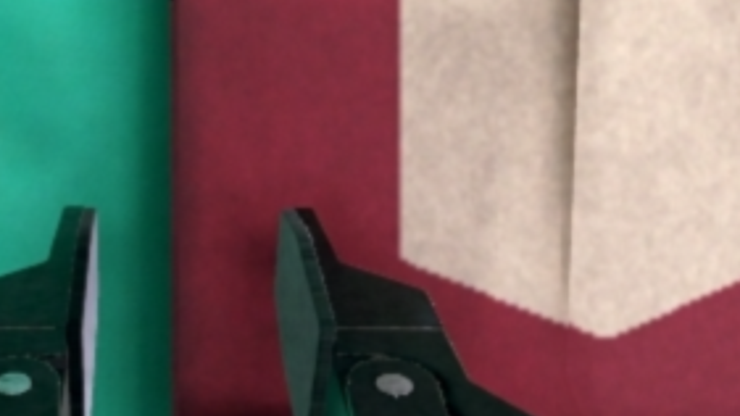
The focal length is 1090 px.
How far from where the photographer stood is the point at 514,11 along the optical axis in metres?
0.188

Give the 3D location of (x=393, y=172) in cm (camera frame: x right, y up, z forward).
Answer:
(0.3, 0.6, 18.2)

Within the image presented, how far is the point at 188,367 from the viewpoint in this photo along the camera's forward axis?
0.173m

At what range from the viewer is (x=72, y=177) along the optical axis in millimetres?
182

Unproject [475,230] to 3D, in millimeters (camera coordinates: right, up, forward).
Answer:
(17, -4, 184)

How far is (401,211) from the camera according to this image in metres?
0.182

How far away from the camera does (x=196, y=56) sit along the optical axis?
176 millimetres

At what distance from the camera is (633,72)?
18.7cm

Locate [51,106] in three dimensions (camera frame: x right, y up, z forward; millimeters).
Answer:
(-54, 17, 180)

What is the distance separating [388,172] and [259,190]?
21mm

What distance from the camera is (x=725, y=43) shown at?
19.3 centimetres

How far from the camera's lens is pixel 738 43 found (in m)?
0.194

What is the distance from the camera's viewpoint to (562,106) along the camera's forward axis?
0.189 meters
